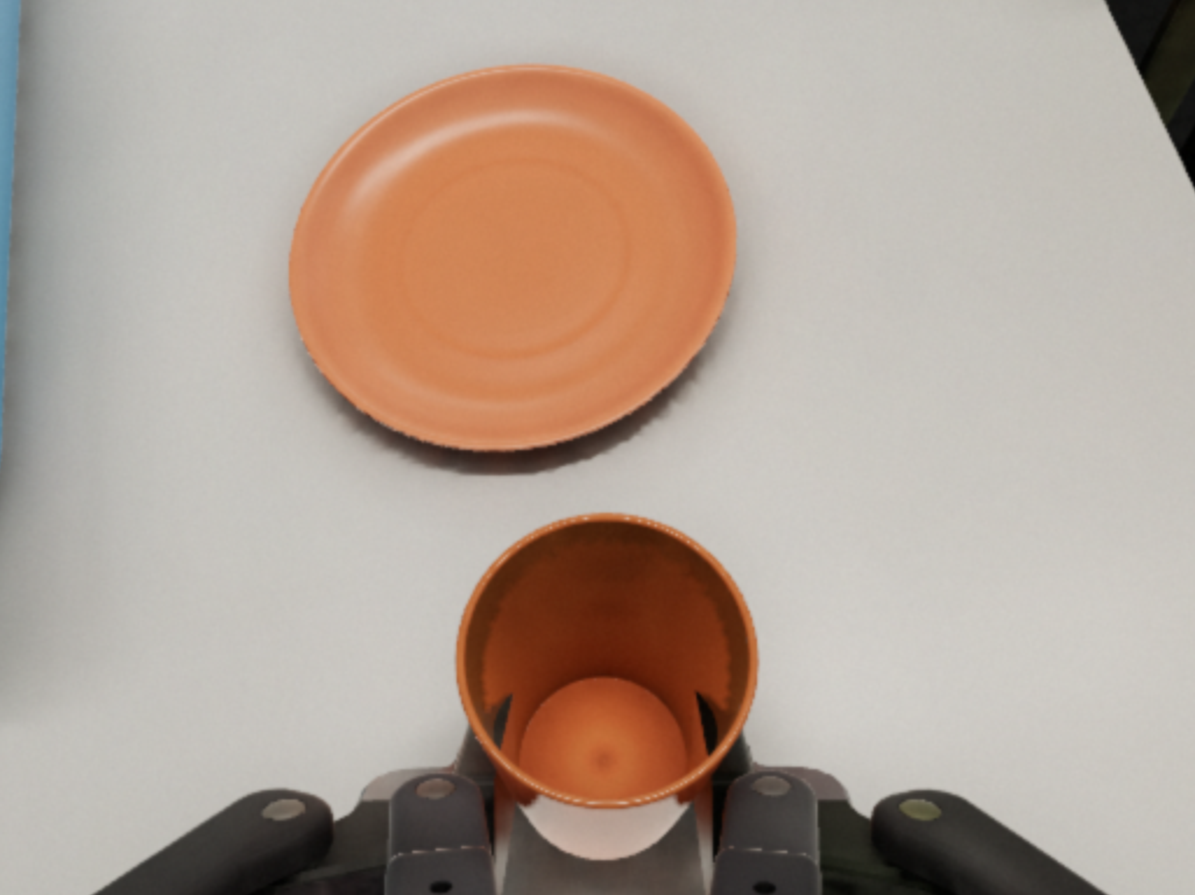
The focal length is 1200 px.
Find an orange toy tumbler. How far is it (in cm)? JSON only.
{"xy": [618, 726], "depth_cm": 20.6}
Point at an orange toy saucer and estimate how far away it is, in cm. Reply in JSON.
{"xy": [576, 206], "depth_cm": 27.2}
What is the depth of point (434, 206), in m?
0.28
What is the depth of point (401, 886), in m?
0.13
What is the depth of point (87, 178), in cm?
29.2
